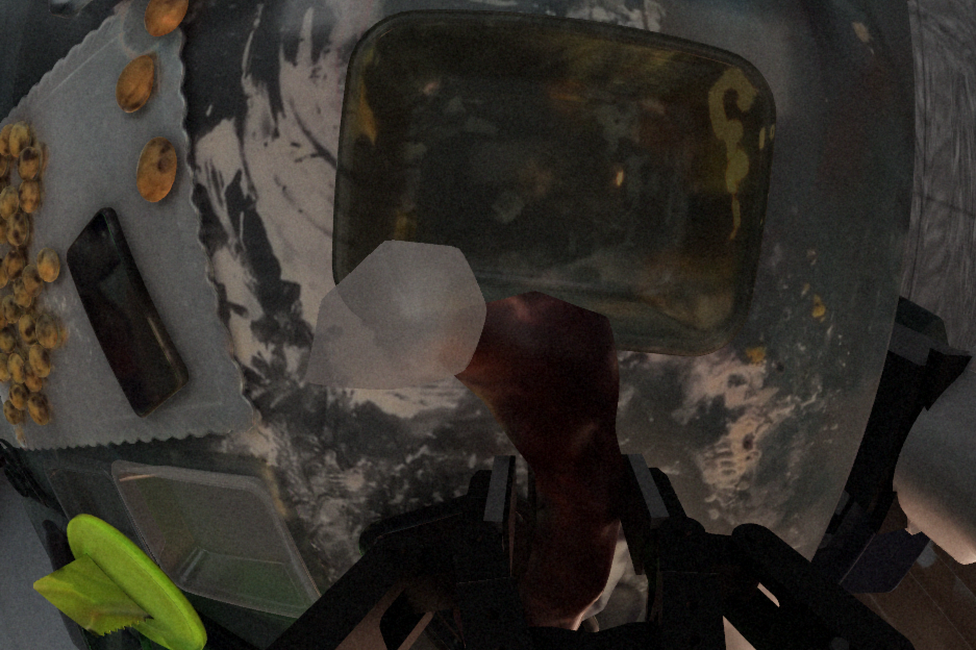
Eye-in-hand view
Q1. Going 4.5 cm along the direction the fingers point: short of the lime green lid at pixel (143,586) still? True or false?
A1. true

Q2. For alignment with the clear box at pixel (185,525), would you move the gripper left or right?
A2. left

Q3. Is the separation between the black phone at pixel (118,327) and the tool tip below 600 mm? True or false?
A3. true

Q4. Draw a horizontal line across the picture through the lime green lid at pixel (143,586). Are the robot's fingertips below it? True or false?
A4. false

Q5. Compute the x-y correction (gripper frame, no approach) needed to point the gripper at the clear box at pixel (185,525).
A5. 32.3 cm left; 15.7 cm down

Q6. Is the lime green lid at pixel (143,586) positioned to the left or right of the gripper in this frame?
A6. left

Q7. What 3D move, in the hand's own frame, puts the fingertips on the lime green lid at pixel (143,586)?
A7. 38.1 cm left; 21.4 cm down; 7.1 cm forward

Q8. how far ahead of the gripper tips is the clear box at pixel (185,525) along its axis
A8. ~11.8 cm

